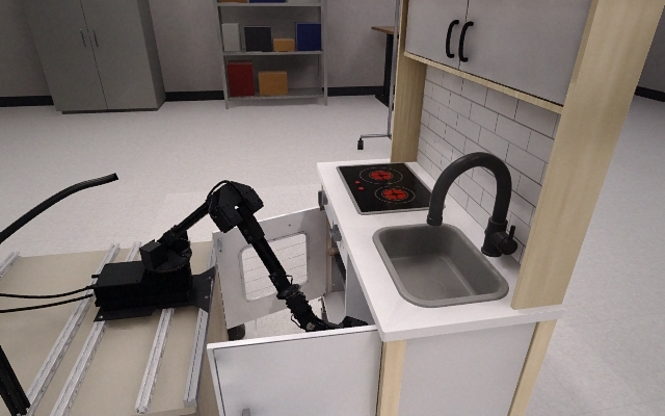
1. From where this photo was taken, how far away is the tap lever at (x=510, y=242)?
A: 37.9 cm
B: 66.8 cm
B
2. Does the spot at (x=299, y=231) lie farther from the camera than the spot at (x=493, y=266)?
A: No
B: Yes
B
3. nearer the camera? the spot at (x=461, y=107) or the spot at (x=543, y=392)
A: the spot at (x=461, y=107)
B: the spot at (x=543, y=392)
A
4. what depth is the spot at (x=635, y=399) at
A: 112.5 cm
B: 10.6 cm
C: 23.3 cm
D: 51.2 cm
A
5. Estimate the camera's range to the spot at (x=373, y=206).
A: 153.3 cm
B: 463.7 cm
C: 88.1 cm
D: 266.6 cm
C
6. Could you tell me how far apart the spot at (x=493, y=266) and the tap lever at (x=510, y=242) really are?
A: 5.0 cm
B: 10.8 cm
C: 23.2 cm
A
7. What's the camera's distance to the spot at (x=616, y=403)?
A: 111.5 cm
B: 47.0 cm
C: 171.9 cm
D: 72.4 cm
A
